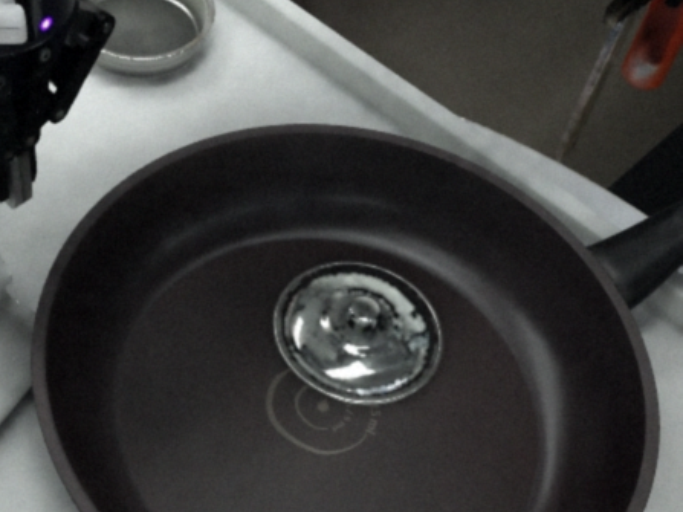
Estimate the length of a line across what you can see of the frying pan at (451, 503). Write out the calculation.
Physical span ≈ 31.4 cm
Opposite edges: (30, 359), (649, 359)
Apparent span = 649 - 30 = 619 px
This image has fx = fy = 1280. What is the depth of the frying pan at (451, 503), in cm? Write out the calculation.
Distance from the camera = focal length * physical span / apparent span = 1280 * 31.4 / 619 = 64.9 cm
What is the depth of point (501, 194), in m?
0.71
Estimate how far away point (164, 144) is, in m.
0.79
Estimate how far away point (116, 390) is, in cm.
67.6
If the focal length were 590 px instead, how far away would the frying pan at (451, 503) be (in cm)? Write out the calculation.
Distance from the camera = focal length * physical span / apparent span = 590 * 31.4 / 619 = 29.9 cm
